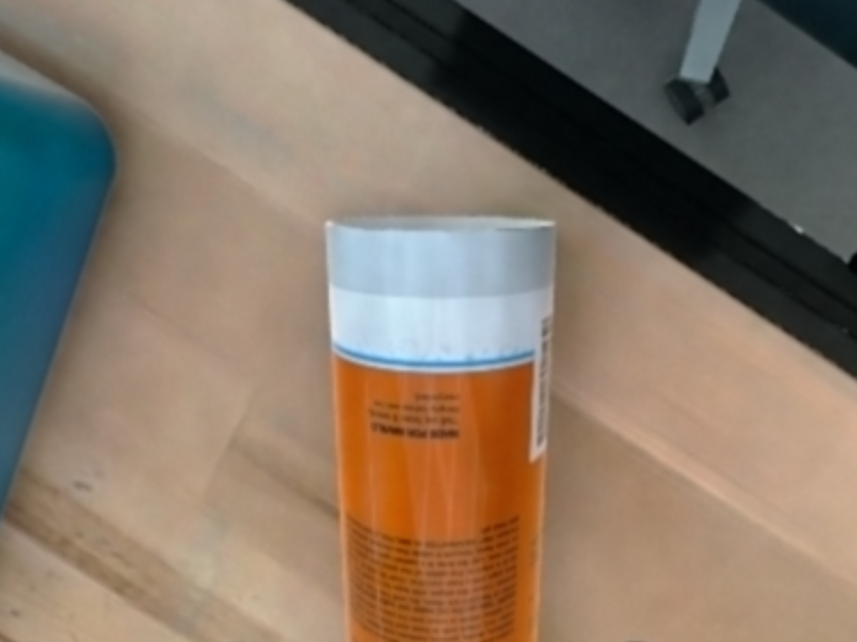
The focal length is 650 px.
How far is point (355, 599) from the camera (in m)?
0.15
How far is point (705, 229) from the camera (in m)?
0.16
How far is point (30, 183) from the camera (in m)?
0.14
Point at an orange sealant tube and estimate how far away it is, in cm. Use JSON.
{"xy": [465, 558], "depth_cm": 13.4}
